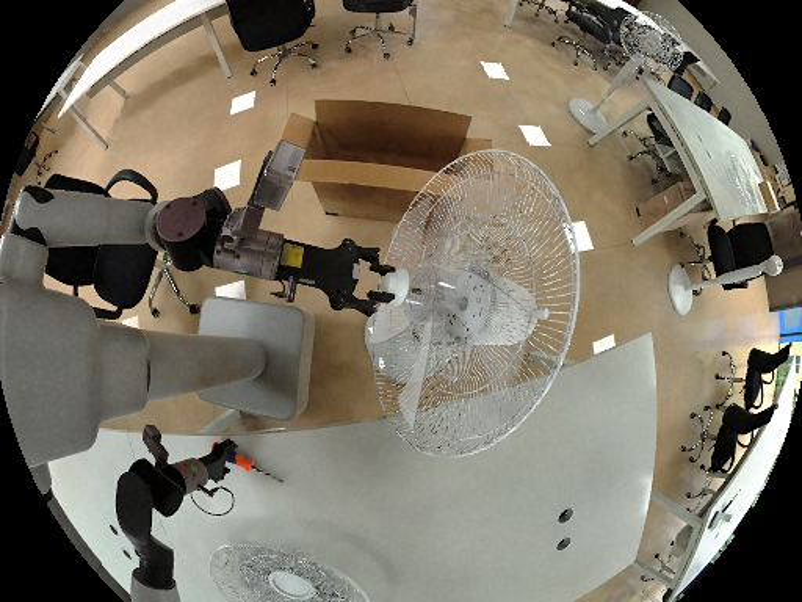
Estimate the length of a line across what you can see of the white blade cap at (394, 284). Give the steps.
True span ≈ 4.3 cm
Opposite edges: (394, 272), (394, 305)
Apparent span = 305 − 272 = 33 px
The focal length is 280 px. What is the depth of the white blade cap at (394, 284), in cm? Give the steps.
Depth = focal length × true span ÷ apparent span = 280 × 4.3 ÷ 33 = 36.5 cm
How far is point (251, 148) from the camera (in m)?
1.424
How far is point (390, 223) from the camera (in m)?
1.398
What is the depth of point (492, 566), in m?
0.495
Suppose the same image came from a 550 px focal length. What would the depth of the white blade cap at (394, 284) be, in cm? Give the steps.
Depth = focal length × true span ÷ apparent span = 550 × 4.3 ÷ 33 = 71.7 cm
